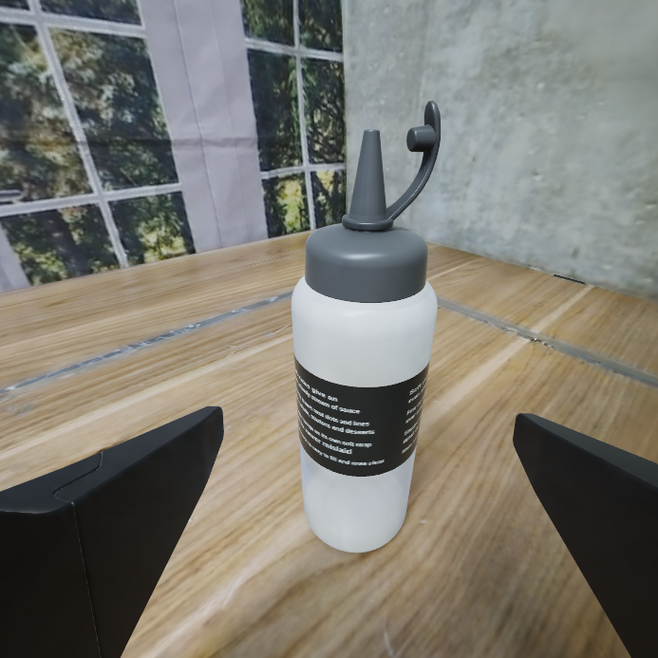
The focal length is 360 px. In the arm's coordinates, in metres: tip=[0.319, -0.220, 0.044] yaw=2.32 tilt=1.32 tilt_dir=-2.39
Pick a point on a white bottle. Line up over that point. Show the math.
White bottle: at (352, 340)
Where the gripper would land: (356, 620)
Offset right in the image ≈ -0.005 m
Offset up in the image ≈ 0.027 m
Image right, in the arm's axes = (cos(yaw), sin(yaw)) = (cos(2.32), sin(2.32)) = (-0.681, 0.732)
Image up, in the arm's axes = (-sin(yaw), cos(yaw)) = (-0.732, -0.681)
Move = offset right × image right + offset up × image up = -0.005 × (-0.681, 0.732) + 0.027 × (-0.732, -0.681) = (-0.016, -0.022) m
Goal = tip + move = (0.319, -0.220) + (-0.016, -0.022) = (0.303, -0.242) m
Distance to move = √((-0.016)² + (-0.022)²) = 0.027 m
Lined up already (within 0.02 m)? 0.027 ≥ 0.02, so no
